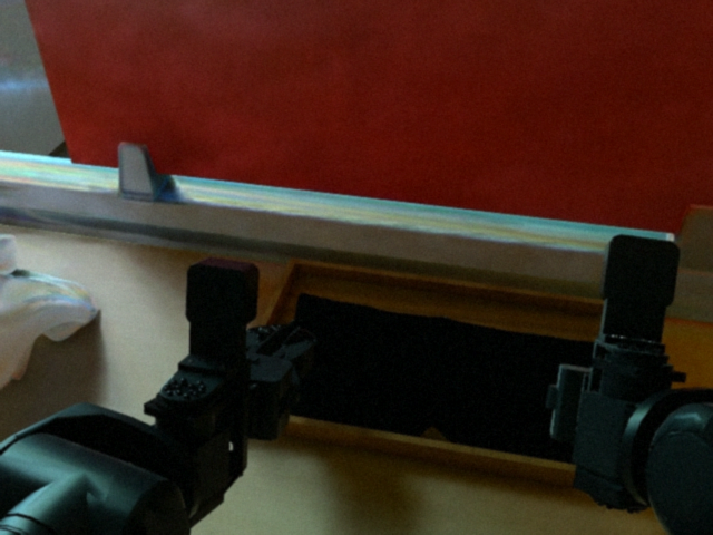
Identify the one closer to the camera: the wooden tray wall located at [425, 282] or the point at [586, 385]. the point at [586, 385]
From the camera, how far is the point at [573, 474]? 75.2 cm
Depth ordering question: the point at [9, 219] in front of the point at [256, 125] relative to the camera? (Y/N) N
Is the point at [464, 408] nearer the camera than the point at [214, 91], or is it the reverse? the point at [464, 408]
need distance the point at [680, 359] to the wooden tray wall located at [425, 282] 28.9 cm
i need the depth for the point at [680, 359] 88.3 cm
